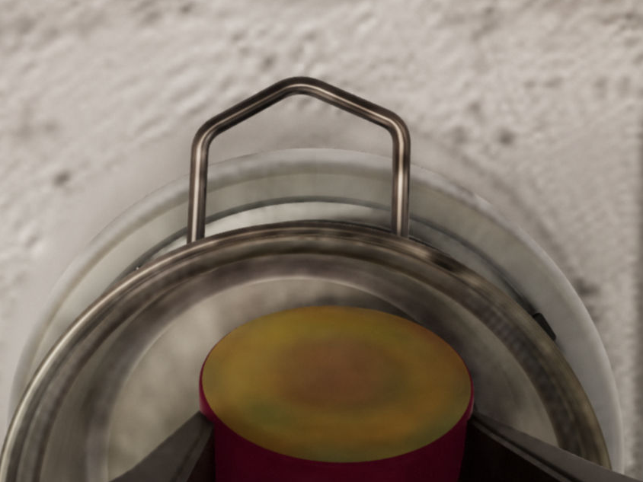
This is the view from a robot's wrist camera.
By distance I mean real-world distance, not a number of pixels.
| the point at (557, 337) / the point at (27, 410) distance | 104 mm |
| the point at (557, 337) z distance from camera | 161 mm |
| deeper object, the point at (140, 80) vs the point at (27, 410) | The point at (140, 80) |
